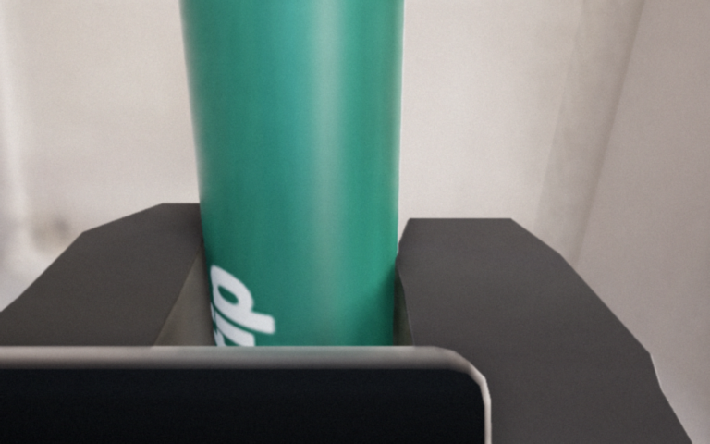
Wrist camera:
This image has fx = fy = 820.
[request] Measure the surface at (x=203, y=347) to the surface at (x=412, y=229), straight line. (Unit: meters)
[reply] The distance is about 0.056 m.
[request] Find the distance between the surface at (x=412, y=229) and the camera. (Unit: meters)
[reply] Approximately 0.077 m.
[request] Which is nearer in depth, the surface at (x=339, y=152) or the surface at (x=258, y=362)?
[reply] The surface at (x=258, y=362) is nearer.
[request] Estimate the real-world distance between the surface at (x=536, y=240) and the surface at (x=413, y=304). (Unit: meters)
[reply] Somewhere around 0.017 m.
